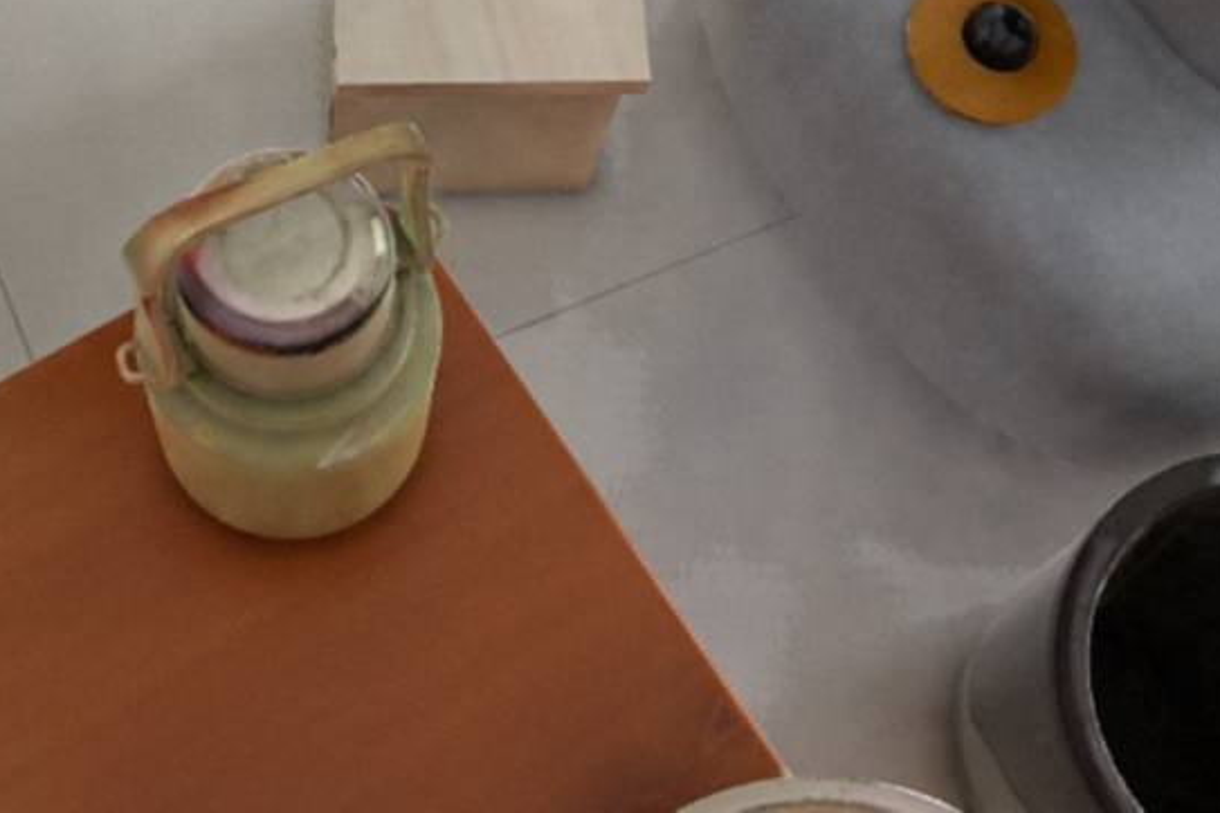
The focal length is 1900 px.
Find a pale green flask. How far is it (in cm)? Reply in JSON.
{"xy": [243, 466], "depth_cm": 63.0}
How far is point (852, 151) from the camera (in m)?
1.097
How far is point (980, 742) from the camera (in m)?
1.116
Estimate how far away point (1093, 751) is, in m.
0.927
